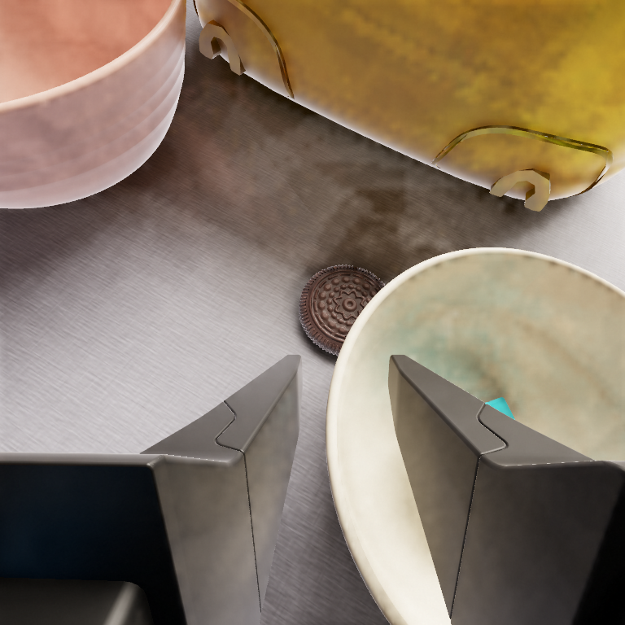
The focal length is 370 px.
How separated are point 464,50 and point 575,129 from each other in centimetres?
5.5

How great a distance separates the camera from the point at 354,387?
0.127m

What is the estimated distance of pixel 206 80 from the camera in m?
0.223

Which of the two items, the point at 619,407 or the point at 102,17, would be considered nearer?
the point at 619,407

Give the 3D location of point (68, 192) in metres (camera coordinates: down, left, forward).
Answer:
(-0.046, 0.094, 0.144)

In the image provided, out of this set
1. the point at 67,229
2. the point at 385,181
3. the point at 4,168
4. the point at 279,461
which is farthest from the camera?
the point at 385,181

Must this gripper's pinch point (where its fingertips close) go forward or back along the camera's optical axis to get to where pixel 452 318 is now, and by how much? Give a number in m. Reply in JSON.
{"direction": "forward", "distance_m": 0.037}

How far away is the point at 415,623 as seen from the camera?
0.281ft

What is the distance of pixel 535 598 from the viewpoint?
0.043 metres

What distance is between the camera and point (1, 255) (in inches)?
6.47

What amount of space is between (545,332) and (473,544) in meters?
0.109

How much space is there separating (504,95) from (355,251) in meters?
0.087

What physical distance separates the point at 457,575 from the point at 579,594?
0.105ft

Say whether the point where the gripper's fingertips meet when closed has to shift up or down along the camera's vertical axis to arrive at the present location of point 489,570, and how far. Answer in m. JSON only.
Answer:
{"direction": "down", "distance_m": 0.019}

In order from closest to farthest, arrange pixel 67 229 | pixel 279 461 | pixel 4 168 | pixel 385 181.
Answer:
pixel 279 461
pixel 4 168
pixel 67 229
pixel 385 181

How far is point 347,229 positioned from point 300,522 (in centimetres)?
13.3

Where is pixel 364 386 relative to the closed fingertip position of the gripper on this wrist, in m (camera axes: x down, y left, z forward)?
(0.009, -0.009, 0.026)

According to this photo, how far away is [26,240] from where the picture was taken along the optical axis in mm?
169

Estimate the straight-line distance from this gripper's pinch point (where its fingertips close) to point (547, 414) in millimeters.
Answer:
95

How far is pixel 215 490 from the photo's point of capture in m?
0.046

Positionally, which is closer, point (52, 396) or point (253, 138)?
point (52, 396)

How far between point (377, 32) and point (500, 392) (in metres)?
0.154

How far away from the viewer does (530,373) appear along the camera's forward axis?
0.149 m

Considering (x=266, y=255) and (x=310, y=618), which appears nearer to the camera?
(x=310, y=618)

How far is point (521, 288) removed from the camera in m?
0.132

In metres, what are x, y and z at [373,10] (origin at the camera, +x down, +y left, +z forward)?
(-0.116, -0.024, 0.143)

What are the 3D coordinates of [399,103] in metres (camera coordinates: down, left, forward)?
(-0.095, -0.040, 0.169)
